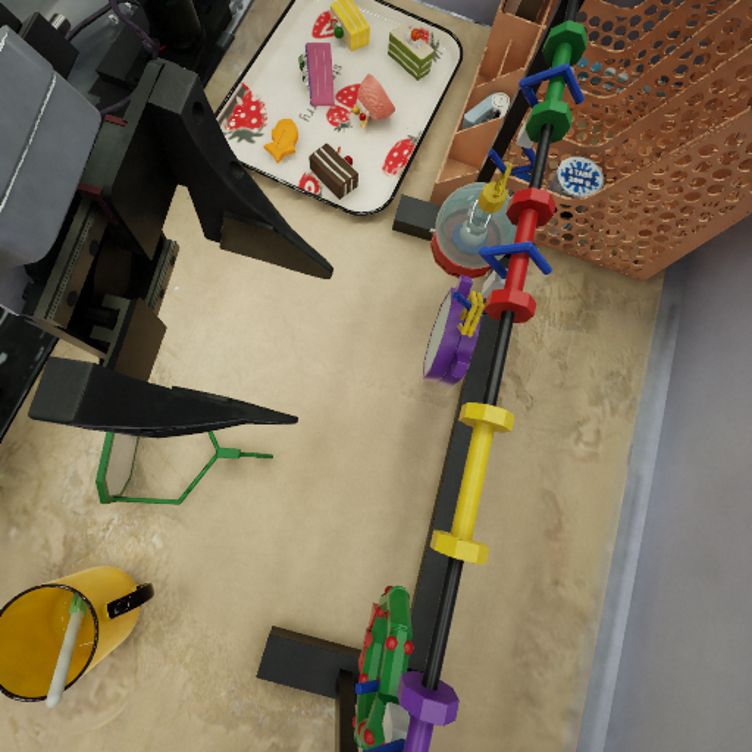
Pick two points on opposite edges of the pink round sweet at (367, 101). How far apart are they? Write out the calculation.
Actual size ≈ 5.0 cm
Endpoints: (352, 111), (384, 91)
Size in pixels = √((384 − 352)² + (111 − 91)²) = 38 px
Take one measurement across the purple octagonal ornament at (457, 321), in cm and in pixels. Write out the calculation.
Actual size ≈ 9.4 cm
Endpoints: (440, 384), (470, 277)
Size in pixels = √((470 − 440)² + (384 − 277)²) = 111 px
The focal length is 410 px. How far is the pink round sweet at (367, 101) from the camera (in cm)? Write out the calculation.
Distance = focal length × actual size / size in pixels = 410 × 5.0 / 38 = 53.9 cm
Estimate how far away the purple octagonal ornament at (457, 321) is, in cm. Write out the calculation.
Distance = focal length × actual size / size in pixels = 410 × 9.4 / 111 = 34.7 cm
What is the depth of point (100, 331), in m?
0.180
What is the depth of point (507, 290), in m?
0.211
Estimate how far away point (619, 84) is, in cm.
57.7
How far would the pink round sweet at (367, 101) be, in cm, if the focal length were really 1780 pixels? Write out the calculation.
Distance = focal length × actual size / size in pixels = 1780 × 5.0 / 38 = 234.2 cm
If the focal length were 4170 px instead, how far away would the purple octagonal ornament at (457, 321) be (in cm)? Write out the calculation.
Distance = focal length × actual size / size in pixels = 4170 × 9.4 / 111 = 353.1 cm
